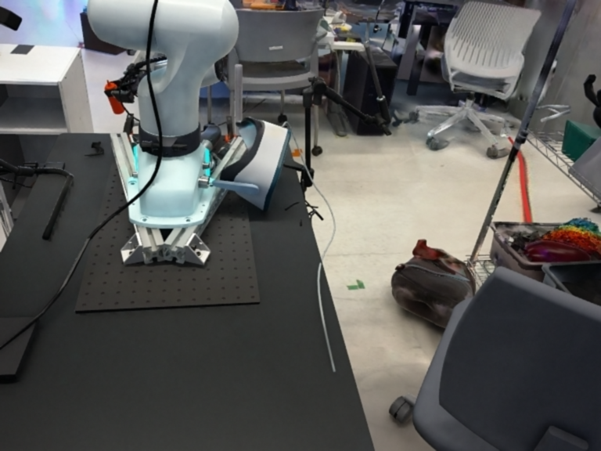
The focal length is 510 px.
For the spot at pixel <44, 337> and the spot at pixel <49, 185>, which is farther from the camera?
spot at pixel <49, 185>

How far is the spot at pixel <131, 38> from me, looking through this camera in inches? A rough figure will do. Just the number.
33

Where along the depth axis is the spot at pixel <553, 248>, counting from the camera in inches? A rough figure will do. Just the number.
73

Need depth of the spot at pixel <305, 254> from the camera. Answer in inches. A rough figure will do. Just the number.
40

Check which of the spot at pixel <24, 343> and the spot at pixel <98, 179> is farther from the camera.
spot at pixel <98, 179>

